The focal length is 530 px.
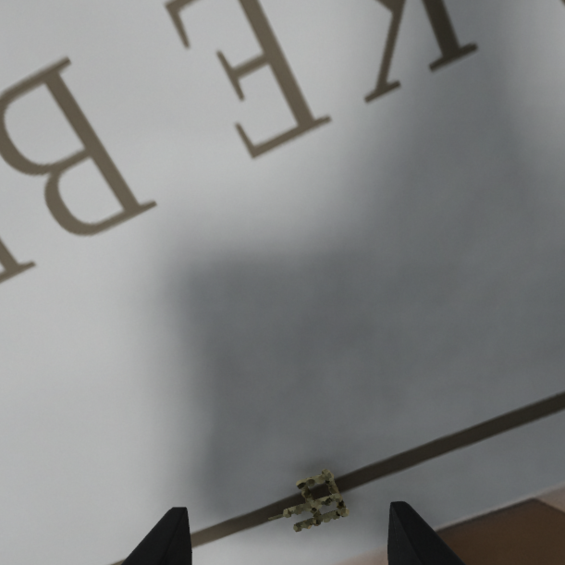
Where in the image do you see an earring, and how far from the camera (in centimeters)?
(314, 508), 11.9 centimeters

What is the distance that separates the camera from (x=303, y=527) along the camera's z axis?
120mm

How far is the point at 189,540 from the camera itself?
10.0 cm

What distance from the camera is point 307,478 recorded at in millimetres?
116

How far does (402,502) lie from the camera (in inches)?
3.84

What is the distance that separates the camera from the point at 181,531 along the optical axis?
0.094m

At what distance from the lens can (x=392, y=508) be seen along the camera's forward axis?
9.7 cm

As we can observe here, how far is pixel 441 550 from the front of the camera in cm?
8.0

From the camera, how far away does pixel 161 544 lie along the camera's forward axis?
84 mm
